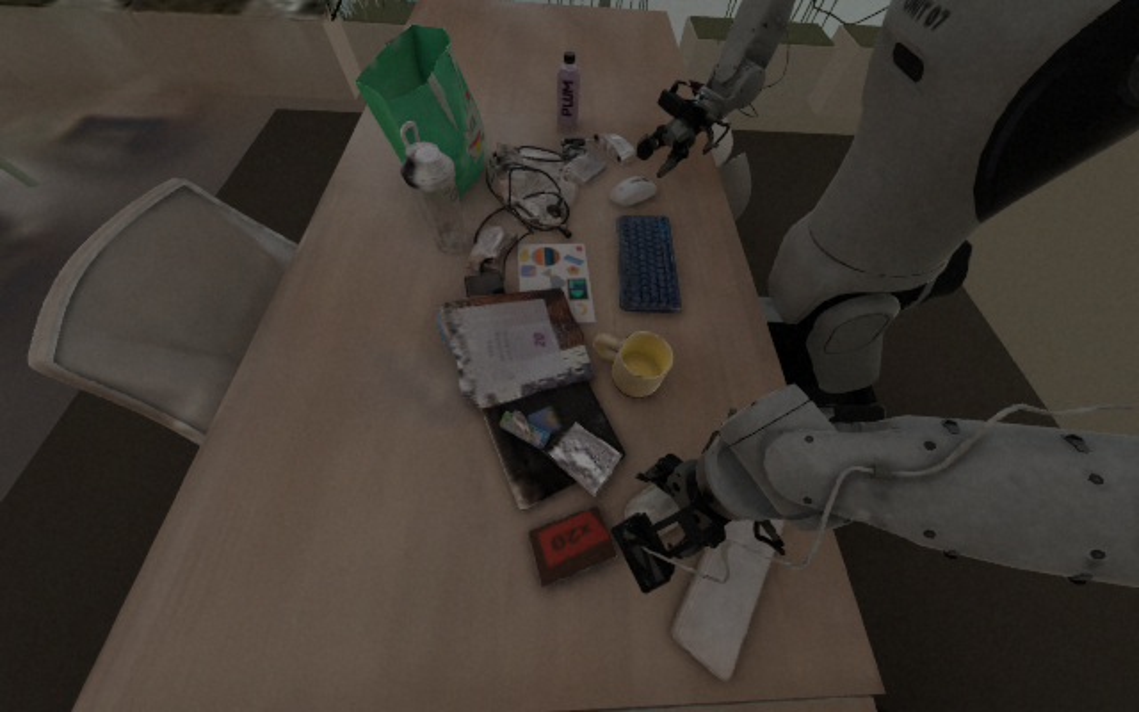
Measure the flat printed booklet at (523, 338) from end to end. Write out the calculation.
Actual size ≈ 24.1 cm
Opposite edges: (455, 358), (577, 323)
Size in the image = √((577 - 455)² + (358 - 323)²) = 127 px
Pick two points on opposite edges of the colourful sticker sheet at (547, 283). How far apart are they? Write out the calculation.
Actual size ≈ 15.1 cm
Opposite edges: (519, 283), (589, 283)
Size in the image = 589 - 519 = 70 px
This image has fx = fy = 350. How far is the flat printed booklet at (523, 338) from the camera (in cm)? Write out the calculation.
Depth = focal length × actual size / size in the image = 350 × 24.1 / 127 = 66.4 cm
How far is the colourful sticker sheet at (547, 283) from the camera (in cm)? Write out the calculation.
Depth = focal length × actual size / size in the image = 350 × 15.1 / 70 = 75.5 cm
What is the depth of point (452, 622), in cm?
47.5
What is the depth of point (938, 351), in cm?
163.3
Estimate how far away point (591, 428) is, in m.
0.600
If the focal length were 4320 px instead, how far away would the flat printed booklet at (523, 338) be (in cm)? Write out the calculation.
Depth = focal length × actual size / size in the image = 4320 × 24.1 / 127 = 819.8 cm
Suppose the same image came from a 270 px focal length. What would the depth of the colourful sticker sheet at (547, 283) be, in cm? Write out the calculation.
Depth = focal length × actual size / size in the image = 270 × 15.1 / 70 = 58.2 cm
